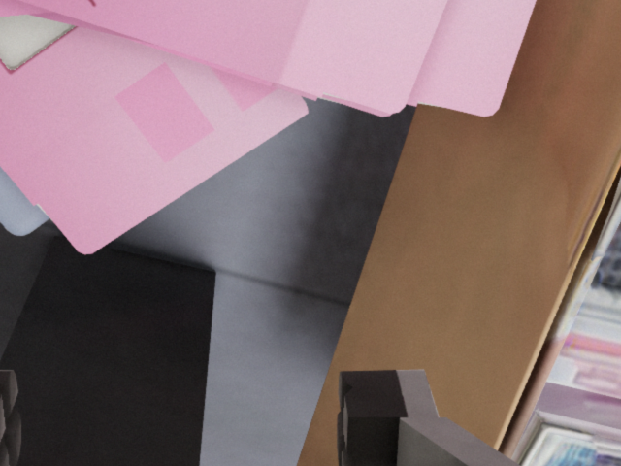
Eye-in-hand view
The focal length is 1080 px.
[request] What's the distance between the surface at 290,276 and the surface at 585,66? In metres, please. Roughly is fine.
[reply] 0.43 metres.
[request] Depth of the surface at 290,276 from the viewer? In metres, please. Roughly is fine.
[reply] 0.93 metres.
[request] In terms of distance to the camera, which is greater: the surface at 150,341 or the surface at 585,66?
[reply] The surface at 150,341.
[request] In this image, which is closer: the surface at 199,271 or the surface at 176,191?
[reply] The surface at 176,191.
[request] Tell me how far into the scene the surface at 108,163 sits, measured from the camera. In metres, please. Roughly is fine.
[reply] 0.59 metres.
